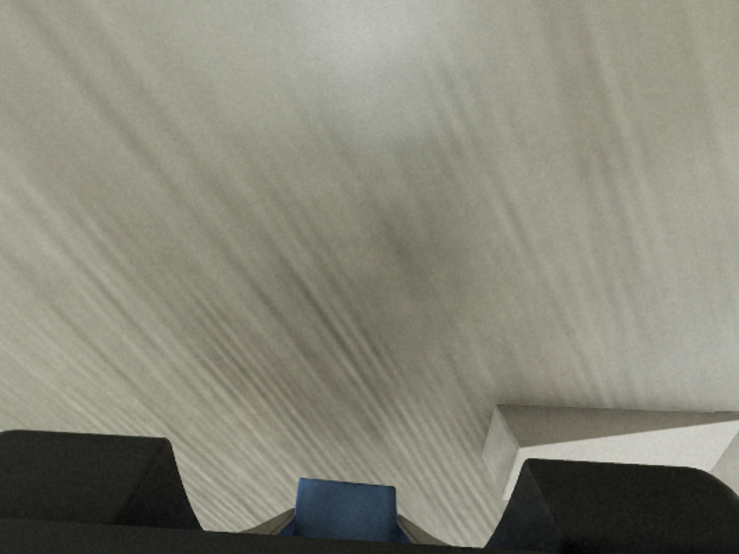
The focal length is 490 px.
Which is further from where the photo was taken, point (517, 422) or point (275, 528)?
point (517, 422)

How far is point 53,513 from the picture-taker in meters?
0.04

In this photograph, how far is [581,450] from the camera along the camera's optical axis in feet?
0.57

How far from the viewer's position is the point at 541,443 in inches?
6.68

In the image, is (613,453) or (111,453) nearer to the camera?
(111,453)

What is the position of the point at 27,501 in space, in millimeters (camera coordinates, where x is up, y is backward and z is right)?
(-20, -41, -30)

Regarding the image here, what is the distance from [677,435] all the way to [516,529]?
0.16m

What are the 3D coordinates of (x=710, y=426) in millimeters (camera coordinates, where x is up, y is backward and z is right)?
(-54, -184, 123)

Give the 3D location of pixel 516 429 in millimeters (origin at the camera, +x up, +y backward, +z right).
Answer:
(-54, -174, 51)

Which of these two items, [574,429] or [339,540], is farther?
[574,429]

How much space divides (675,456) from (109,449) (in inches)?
8.12

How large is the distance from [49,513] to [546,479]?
45mm

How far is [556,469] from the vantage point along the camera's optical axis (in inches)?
1.93

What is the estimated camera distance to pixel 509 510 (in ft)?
0.18

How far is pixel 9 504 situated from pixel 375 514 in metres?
0.11

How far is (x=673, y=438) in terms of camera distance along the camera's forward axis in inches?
7.19

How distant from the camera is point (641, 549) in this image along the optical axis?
4.2 cm

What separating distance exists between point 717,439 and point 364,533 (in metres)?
0.14

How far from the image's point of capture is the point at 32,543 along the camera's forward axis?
0.120ft

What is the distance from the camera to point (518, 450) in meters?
0.17

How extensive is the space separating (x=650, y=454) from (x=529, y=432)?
0.166 feet

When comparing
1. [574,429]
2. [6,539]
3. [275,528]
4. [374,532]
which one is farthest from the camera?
[574,429]

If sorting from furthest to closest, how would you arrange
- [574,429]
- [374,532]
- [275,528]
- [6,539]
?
[574,429]
[374,532]
[275,528]
[6,539]
